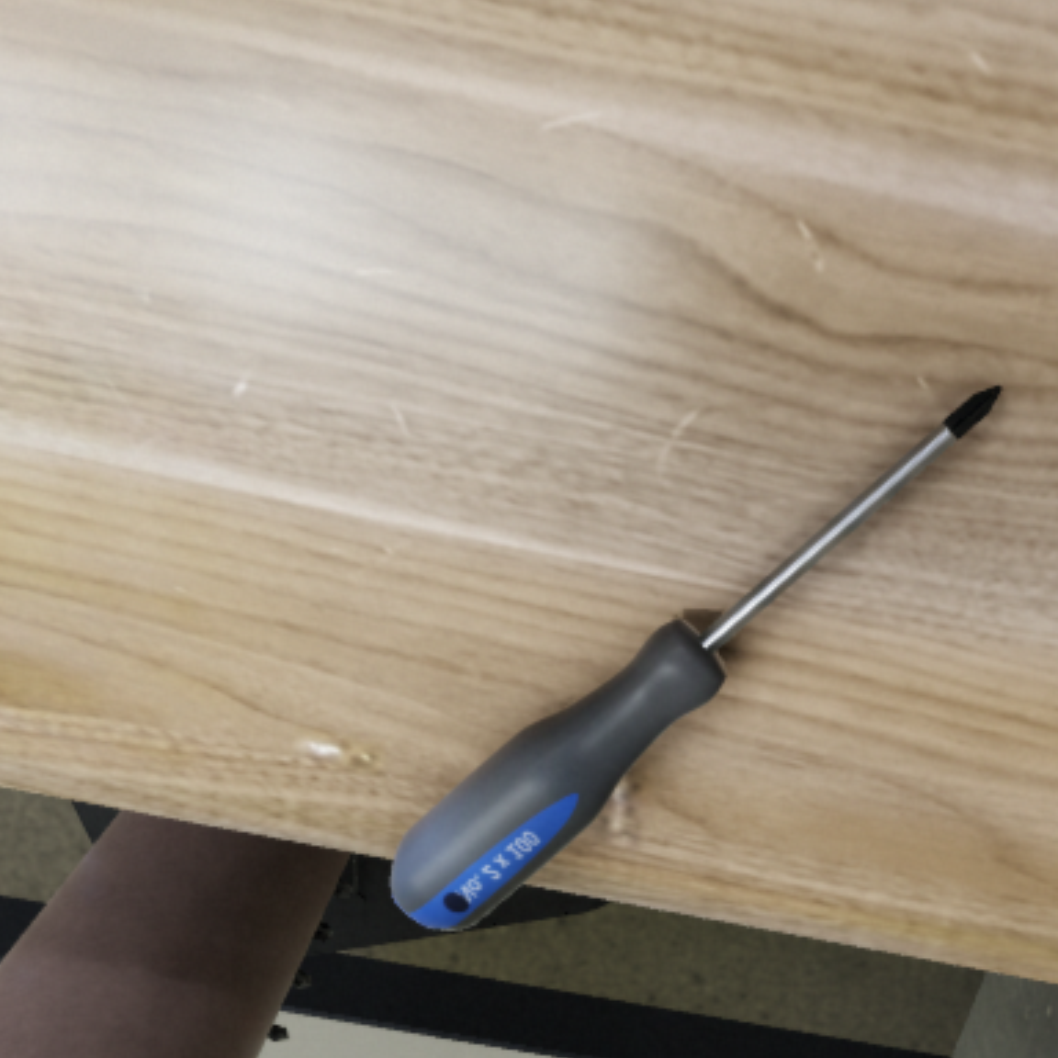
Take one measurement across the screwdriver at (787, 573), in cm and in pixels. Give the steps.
Real size ≈ 20.8 cm
Opposite edges: (402, 911), (1002, 385)
Size in pixels = √((1002 - 402)² + (911 - 385)²) = 798 px
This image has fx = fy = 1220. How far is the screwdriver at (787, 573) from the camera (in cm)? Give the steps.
Distance from the camera = focal length × real size / size in pixels = 1220 × 20.8 / 798 = 31.8 cm
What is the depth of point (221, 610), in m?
0.34
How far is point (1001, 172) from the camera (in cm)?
28.4
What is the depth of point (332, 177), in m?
0.29
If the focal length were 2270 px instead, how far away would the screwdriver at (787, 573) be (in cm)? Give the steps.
Distance from the camera = focal length × real size / size in pixels = 2270 × 20.8 / 798 = 59.2 cm
